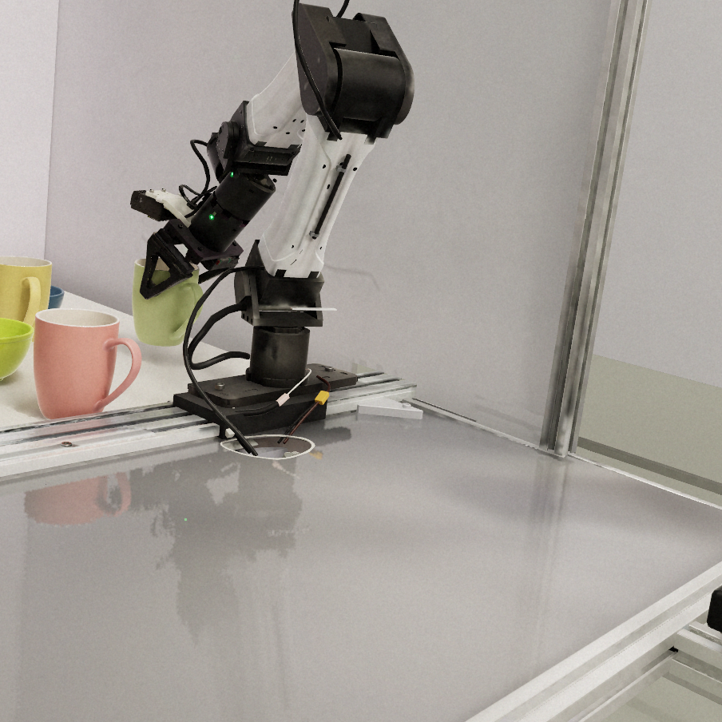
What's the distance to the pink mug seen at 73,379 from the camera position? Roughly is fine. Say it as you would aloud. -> ninety-seven centimetres
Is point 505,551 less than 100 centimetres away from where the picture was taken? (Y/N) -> Y
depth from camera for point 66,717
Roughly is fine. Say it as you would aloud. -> fifty-three centimetres
